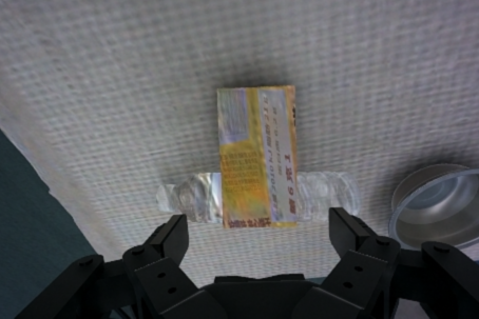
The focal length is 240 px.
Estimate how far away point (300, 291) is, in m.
0.073
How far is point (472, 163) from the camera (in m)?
0.282
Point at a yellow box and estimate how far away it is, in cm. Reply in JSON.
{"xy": [245, 158], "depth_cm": 21.9}
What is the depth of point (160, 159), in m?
0.281
